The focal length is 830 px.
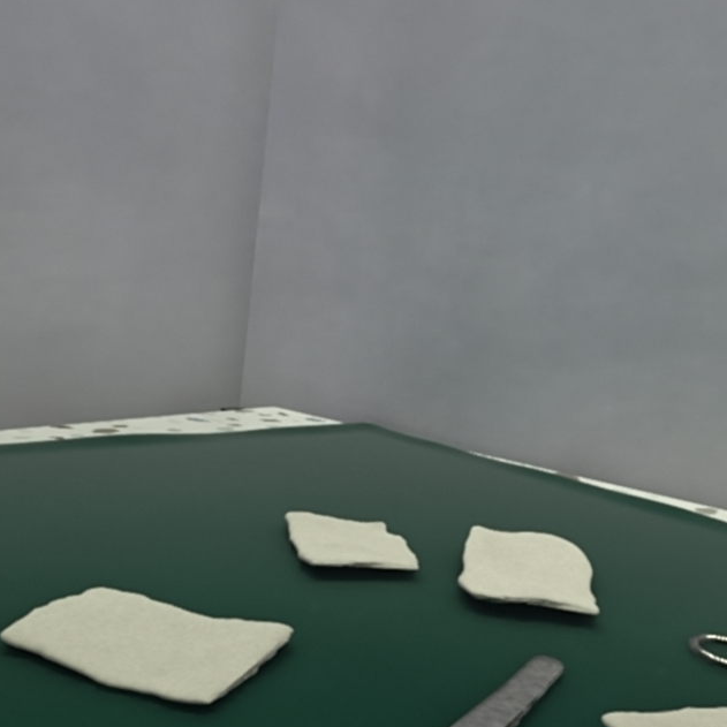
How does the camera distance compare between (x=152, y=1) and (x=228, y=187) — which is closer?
(x=152, y=1)

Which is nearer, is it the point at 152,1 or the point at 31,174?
the point at 31,174

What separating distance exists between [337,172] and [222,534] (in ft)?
1.395

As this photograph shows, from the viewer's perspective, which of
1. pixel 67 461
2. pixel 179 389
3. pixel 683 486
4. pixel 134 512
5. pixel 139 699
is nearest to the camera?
pixel 139 699

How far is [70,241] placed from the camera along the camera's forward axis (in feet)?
1.978

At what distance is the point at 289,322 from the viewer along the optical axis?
2.423 feet

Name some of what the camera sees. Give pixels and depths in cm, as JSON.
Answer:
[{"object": "silver instrument", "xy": [500, 713], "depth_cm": 21.6}]

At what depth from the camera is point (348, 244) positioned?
0.700 metres

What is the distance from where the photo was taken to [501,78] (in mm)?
617

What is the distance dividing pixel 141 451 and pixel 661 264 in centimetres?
35.8

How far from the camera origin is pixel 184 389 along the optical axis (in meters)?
0.715

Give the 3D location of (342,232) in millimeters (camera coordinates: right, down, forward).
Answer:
(-18, -112, 704)

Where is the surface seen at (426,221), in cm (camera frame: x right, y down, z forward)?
(5.0, -11.3, 65.6)

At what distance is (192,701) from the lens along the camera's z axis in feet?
0.689

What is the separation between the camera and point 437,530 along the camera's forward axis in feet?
1.294

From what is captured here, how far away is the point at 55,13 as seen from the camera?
56.7cm

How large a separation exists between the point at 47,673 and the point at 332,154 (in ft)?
1.821

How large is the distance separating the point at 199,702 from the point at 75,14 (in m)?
0.521
